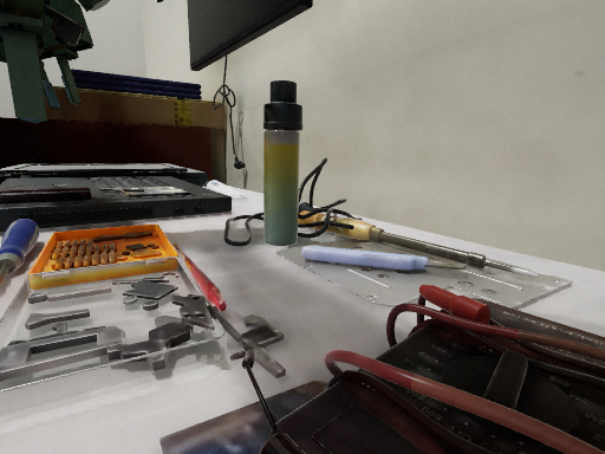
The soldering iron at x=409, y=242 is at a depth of 29.8 centimeters.
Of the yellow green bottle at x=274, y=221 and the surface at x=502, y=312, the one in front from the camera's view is the surface at x=502, y=312.
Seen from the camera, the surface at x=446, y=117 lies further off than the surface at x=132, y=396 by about 35.4 centimeters.
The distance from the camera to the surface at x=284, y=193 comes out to 30.8 centimeters.
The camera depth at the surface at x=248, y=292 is 21.7 centimeters.
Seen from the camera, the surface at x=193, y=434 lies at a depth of 10.6 centimeters.
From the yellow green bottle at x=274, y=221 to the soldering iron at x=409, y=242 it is 12.0 centimeters.
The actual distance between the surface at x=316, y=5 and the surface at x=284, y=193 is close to 55.8 centimeters.
